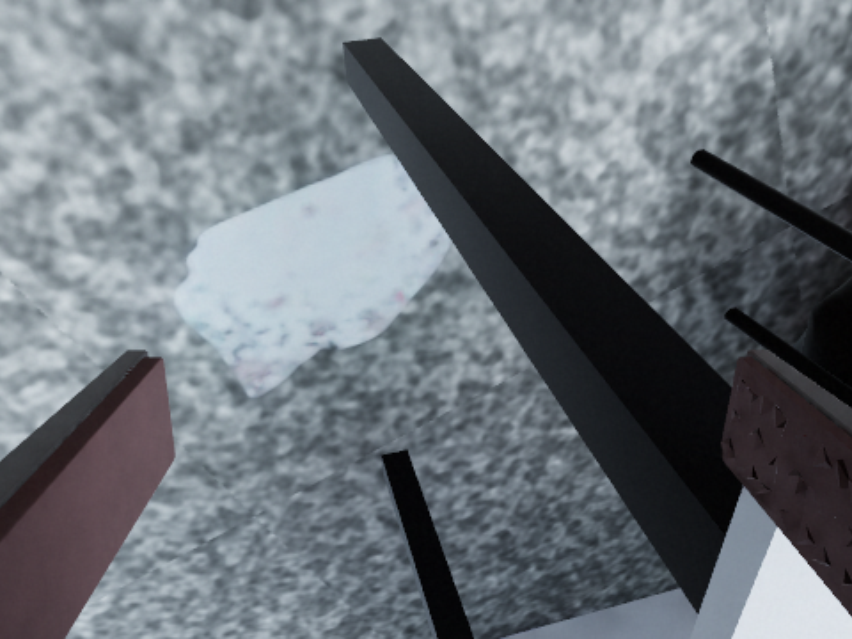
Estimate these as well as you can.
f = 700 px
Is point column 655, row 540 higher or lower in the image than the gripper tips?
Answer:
Lower.
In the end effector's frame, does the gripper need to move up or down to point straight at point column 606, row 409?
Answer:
Down.
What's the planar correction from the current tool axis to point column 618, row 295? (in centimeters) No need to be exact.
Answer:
Right by 9 centimeters; down by 5 centimeters.
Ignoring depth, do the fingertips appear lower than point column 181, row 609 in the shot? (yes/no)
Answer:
No.
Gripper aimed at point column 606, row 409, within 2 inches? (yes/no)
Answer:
No.
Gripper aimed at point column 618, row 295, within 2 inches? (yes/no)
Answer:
No.
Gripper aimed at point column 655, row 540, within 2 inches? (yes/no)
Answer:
No.
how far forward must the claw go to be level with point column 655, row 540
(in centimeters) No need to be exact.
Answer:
12 centimeters.
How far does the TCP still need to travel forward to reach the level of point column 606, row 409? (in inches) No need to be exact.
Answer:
6 inches.
